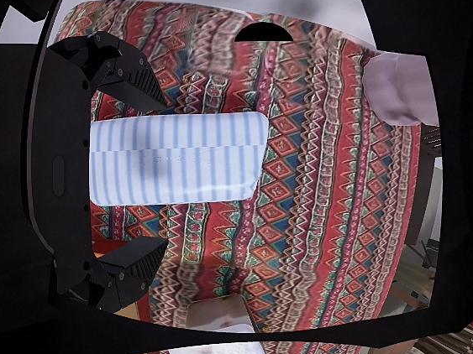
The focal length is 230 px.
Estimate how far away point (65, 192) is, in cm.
6.0
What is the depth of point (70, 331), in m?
0.01
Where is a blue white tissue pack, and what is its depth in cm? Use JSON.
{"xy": [173, 170], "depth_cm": 24.8}
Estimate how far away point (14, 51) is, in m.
0.04
